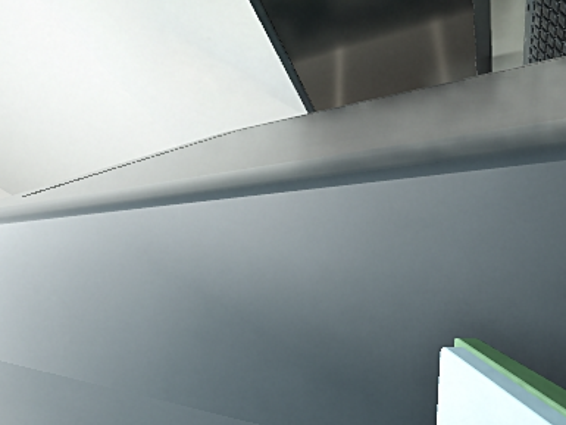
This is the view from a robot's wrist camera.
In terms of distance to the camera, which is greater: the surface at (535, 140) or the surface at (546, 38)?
the surface at (546, 38)
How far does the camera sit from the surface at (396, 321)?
roughly 95 millimeters
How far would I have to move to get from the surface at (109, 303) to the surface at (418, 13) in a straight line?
roughly 666 millimeters
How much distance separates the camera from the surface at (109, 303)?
roughly 124 millimeters
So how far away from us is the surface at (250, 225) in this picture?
roughly 99 millimeters
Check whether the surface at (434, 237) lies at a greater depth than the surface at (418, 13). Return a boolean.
false
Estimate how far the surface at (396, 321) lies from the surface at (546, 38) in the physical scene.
roughly 672 millimeters
